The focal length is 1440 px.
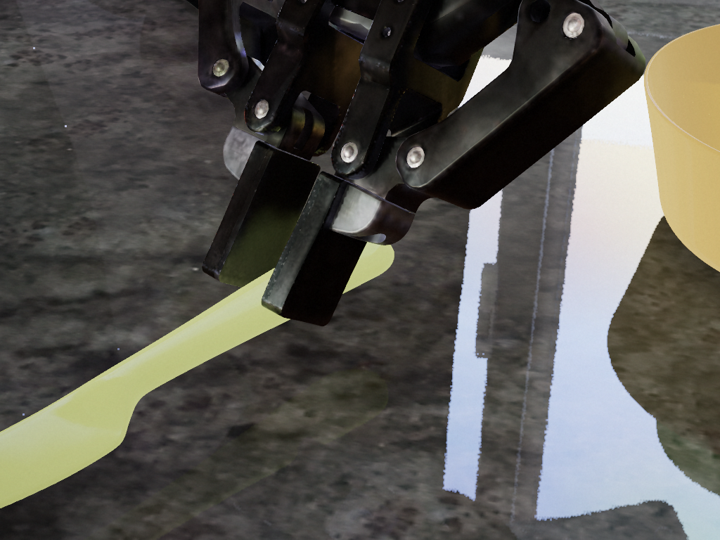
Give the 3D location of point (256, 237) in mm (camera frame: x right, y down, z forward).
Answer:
(-27, -9, 375)

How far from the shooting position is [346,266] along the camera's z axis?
370 millimetres

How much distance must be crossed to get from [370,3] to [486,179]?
0.175 ft

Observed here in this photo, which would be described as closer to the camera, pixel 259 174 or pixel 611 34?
pixel 611 34

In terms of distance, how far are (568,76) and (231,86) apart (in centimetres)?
9.6

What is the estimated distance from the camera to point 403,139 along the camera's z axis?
1.148 feet

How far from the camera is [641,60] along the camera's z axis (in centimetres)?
33.8

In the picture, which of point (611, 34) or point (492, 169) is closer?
point (611, 34)

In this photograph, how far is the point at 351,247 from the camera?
36.8 centimetres

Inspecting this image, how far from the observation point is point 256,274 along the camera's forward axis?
381 millimetres

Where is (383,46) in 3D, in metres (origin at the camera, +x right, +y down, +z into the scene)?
(0.006, -0.054, 0.345)

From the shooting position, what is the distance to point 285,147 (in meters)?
0.372

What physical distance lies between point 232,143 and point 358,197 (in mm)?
44

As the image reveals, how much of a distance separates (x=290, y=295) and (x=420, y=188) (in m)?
0.044

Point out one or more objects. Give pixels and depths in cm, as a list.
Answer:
- yellow-green knife [89,411]: 33.5 cm

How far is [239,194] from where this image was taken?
370mm

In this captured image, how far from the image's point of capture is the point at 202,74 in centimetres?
38.0

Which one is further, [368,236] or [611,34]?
[368,236]
